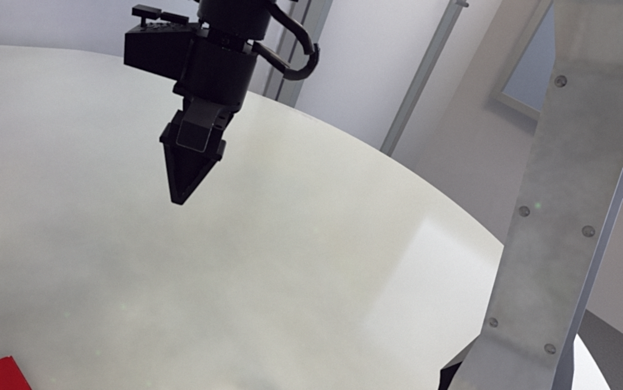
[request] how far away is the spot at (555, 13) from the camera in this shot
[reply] That's 215 millimeters.
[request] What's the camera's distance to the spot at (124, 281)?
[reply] That's 472 millimeters.
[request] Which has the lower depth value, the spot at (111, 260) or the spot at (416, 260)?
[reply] The spot at (111, 260), by the look of it.
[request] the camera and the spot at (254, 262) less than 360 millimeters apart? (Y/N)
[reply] N
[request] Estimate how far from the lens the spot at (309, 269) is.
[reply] 595 millimeters or so.
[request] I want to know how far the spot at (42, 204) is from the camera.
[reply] 525 millimeters from the camera.
